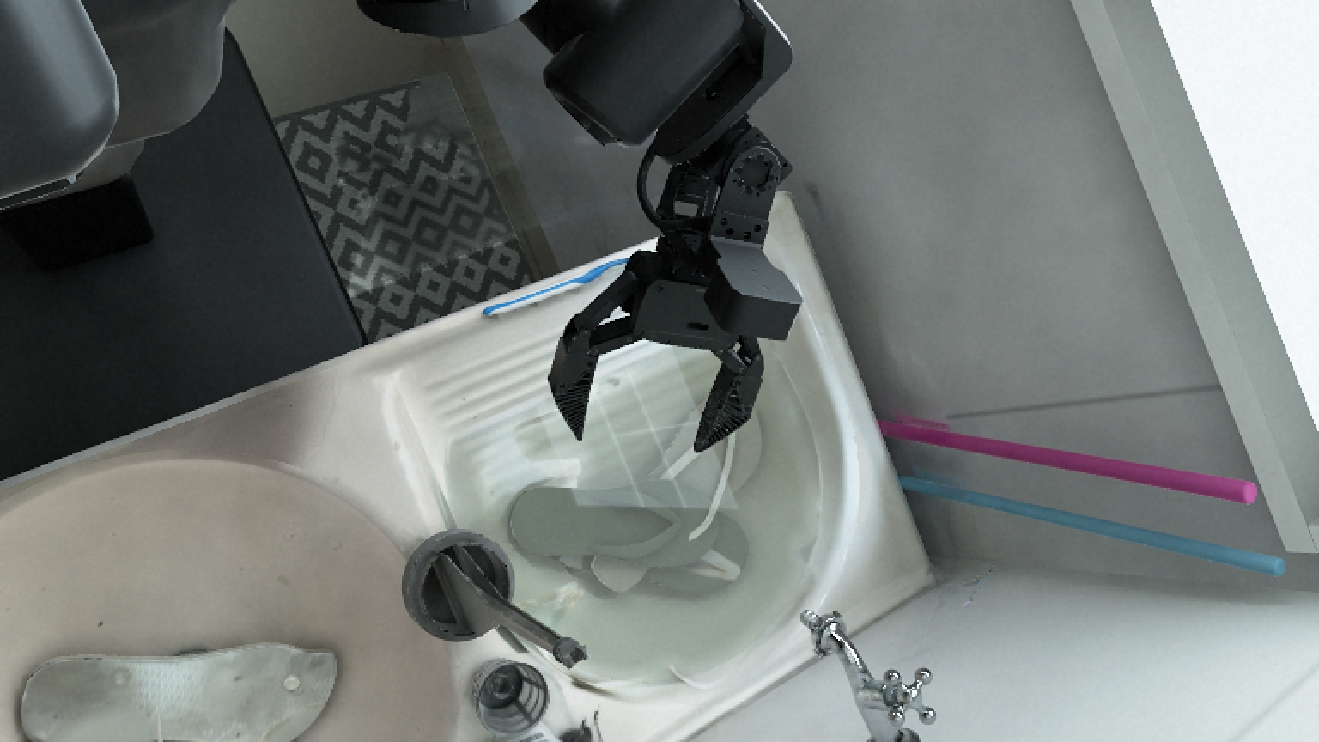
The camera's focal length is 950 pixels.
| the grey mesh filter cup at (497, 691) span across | 0.069 m |
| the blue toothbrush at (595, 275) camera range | 0.960 m |
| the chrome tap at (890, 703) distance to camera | 0.744 m |
